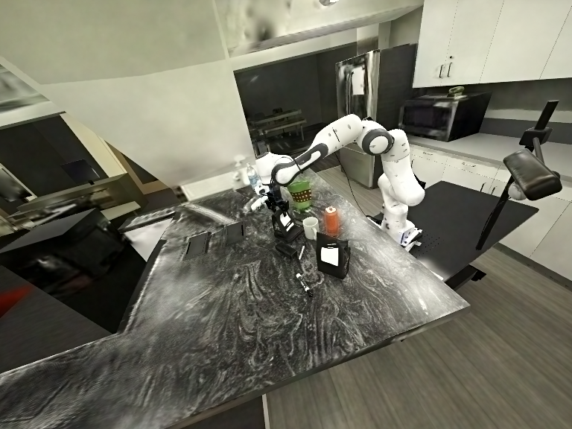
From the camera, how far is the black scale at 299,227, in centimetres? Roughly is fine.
109 cm.
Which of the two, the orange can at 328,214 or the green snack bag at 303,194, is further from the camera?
The green snack bag.
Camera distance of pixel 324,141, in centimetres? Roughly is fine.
76 cm.
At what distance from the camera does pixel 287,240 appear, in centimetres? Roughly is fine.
103 cm.
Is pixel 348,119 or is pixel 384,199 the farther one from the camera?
Pixel 384,199.
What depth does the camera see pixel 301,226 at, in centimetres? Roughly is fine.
112 cm.
